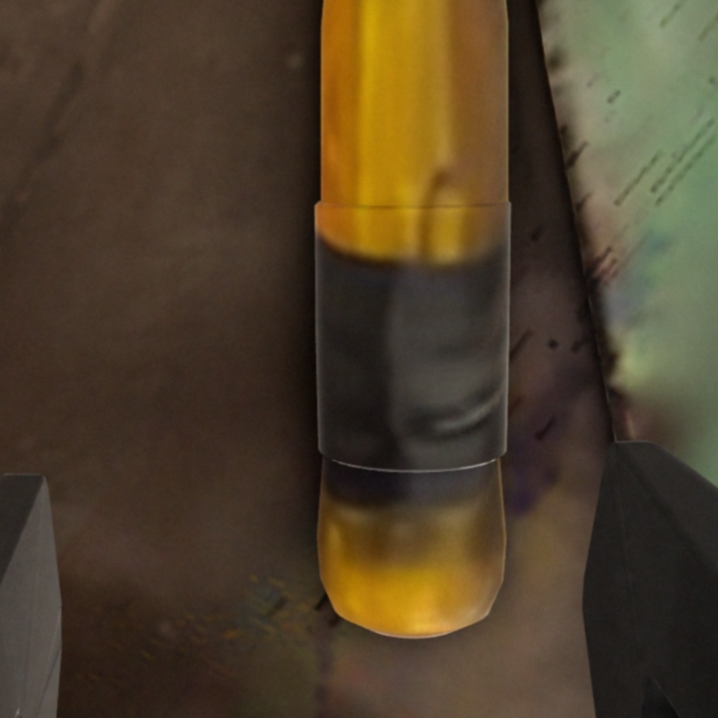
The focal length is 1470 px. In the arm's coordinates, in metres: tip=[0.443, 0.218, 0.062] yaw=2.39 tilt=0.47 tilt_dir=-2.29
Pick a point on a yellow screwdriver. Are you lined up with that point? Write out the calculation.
Yellow screwdriver: at (394, 145)
Spot straight below the gripper: (308, 381)
Gap right in the image ~ 0.006 m
Gap up in the image ~ 0.024 m
Image right, in the arm's axes = (cos(yaw), sin(yaw)) = (cos(2.39), sin(2.39)) = (-0.731, 0.683)
Image up, in the arm's axes = (-sin(yaw), cos(yaw)) = (-0.683, -0.731)
Move = gap right * image right + gap up * image up = 0.006 * (-0.731, 0.683) + 0.024 * (-0.683, -0.731) = (-0.021, -0.013) m
Goal = tip + move = (0.443, 0.218) + (-0.021, -0.013) = (0.422, 0.205) m
Distance to move = sqrt((-0.021)**2 + (-0.013)**2) = 0.025 m
Lined up (within 0.02 m)? 0.025 >= 0.02, so no
